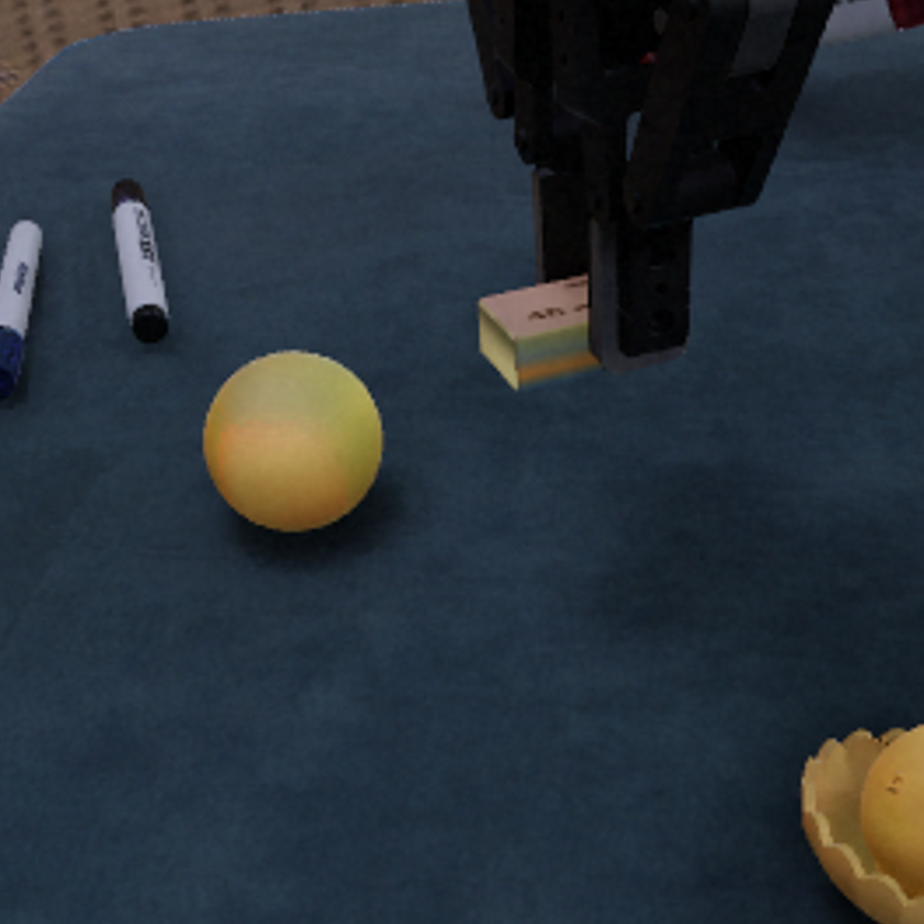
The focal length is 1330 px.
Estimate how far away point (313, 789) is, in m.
0.292
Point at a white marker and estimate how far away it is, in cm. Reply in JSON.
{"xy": [138, 288], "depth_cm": 49.9}
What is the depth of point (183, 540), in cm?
38.0
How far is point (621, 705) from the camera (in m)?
0.303
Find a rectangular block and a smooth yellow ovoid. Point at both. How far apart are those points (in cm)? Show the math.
Rectangular block: at (519, 337), depth ~ 30.0 cm
Smooth yellow ovoid: at (292, 449), depth ~ 35.3 cm
Offset across the image ~ 6.3 cm
Depth offset = 35.3 - 30.0 = 5.3 cm
Straight-line distance = sqrt(offset across the image**2 + depth offset**2) = sqrt(6.3**2 + 5.3**2) = 8.2 cm
